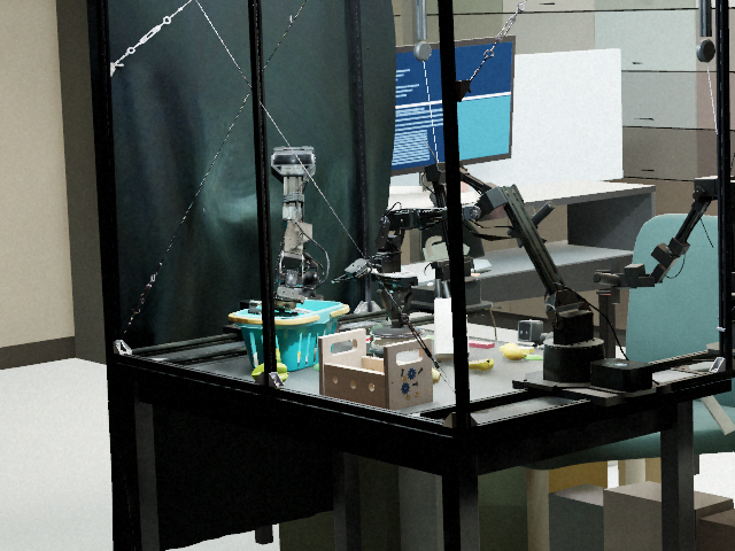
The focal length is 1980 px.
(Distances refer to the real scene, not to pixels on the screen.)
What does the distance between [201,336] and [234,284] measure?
0.16 m

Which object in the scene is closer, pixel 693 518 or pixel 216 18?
pixel 693 518

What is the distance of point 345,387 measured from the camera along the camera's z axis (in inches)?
158.81

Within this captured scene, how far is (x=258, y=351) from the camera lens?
4404 mm

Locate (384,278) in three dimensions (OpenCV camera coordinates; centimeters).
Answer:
(3.7, 0.6, 439.0)

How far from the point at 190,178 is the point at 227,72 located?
274 millimetres

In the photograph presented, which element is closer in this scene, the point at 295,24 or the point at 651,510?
the point at 651,510

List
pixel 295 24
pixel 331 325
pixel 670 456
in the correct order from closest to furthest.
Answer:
pixel 670 456
pixel 331 325
pixel 295 24

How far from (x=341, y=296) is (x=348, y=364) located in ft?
3.18

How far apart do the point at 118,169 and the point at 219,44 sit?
411 millimetres

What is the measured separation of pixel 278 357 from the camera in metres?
4.41

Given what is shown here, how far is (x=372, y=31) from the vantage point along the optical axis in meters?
5.07

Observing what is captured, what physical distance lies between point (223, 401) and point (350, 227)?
34.86 inches

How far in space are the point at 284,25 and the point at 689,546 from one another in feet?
5.38

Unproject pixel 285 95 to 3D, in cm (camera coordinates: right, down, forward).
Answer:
(-20.3, -44.3, 489.3)

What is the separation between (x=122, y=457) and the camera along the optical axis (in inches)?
184.49

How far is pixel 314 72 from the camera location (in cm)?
493.0

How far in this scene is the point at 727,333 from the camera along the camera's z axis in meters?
4.15

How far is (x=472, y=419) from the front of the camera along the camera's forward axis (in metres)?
3.70

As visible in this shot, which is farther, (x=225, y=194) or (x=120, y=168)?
(x=225, y=194)

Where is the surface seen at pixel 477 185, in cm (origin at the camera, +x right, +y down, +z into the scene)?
(27.7, -22.7, 500.3)

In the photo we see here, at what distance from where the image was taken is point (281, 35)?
4.88m

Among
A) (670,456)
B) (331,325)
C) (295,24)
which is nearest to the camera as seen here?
(670,456)
